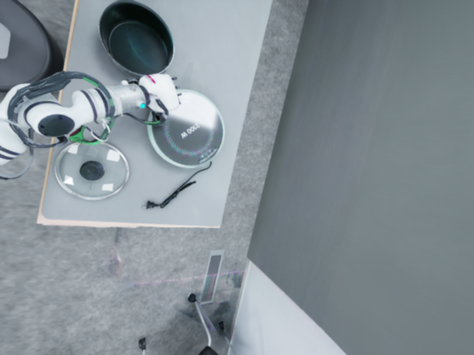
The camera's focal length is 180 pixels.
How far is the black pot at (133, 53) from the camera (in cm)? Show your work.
True size ~ 19.3 cm
Edges: (110, 56), (163, 20)
Apparent size = sqrt((163 - 110)**2 + (56 - 20)**2) = 64 px
Distance from the camera = focal length * true size / apparent size = 180 * 19.3 / 64 = 54.3 cm
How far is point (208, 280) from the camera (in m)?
1.757
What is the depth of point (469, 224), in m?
0.702
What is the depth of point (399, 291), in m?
0.842
